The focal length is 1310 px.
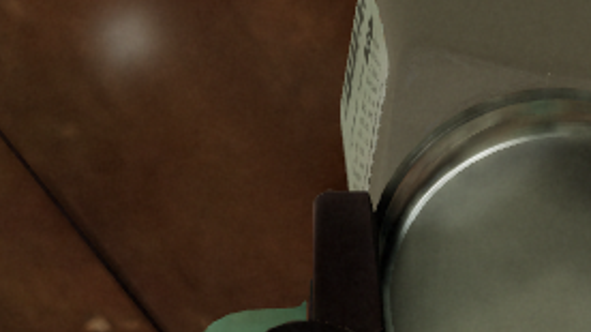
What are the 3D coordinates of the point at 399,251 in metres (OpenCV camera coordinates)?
(0.012, 0.010, 0.153)

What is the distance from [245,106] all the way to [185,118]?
1.3cm

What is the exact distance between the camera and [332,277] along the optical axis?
140 millimetres

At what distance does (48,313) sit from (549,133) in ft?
0.575

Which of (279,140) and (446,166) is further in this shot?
(279,140)

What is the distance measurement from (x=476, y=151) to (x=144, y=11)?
0.134 metres

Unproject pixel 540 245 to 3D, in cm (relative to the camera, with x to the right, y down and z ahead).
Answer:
(2.8, 0.9, 15.3)

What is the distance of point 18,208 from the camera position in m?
0.286

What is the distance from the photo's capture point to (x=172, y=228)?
288mm

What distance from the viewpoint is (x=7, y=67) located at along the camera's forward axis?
27.4 cm

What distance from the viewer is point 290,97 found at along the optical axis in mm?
275

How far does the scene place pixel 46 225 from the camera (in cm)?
28.8

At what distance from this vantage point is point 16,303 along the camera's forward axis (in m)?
0.296

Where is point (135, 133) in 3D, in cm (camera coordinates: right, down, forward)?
(-3.4, -0.7, 27.9)

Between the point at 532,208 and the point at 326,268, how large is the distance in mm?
26

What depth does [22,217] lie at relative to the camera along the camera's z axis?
287 mm

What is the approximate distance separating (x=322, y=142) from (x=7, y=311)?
8.2 cm

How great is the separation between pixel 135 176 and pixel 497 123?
143 millimetres

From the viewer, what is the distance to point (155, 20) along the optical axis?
26.9 centimetres
